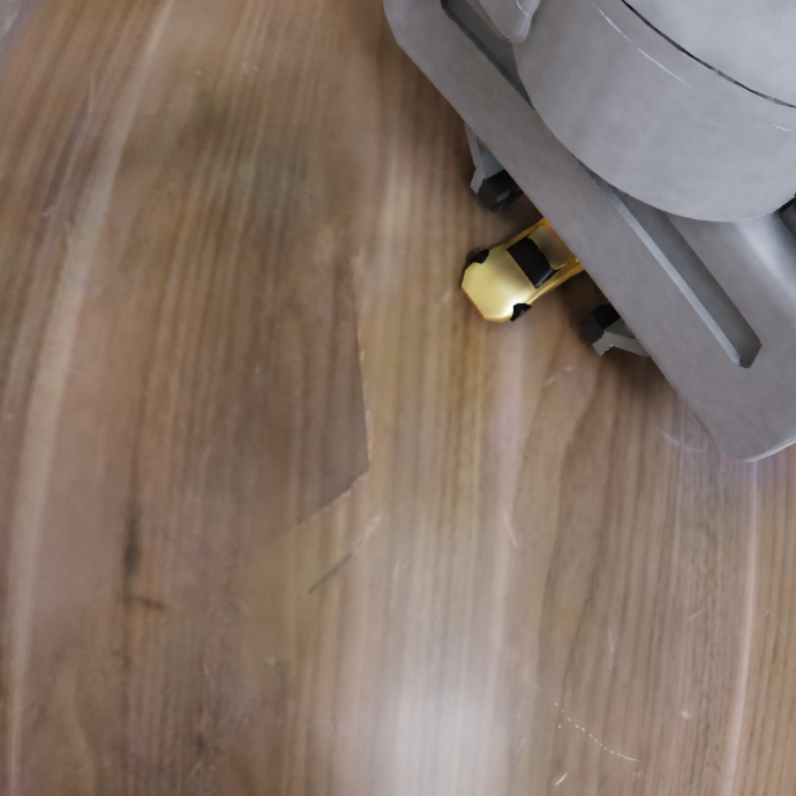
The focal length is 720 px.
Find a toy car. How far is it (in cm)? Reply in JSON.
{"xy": [524, 280], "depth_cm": 27.5}
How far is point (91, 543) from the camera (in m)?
0.239
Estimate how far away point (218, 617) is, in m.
0.237
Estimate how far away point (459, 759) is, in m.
0.230
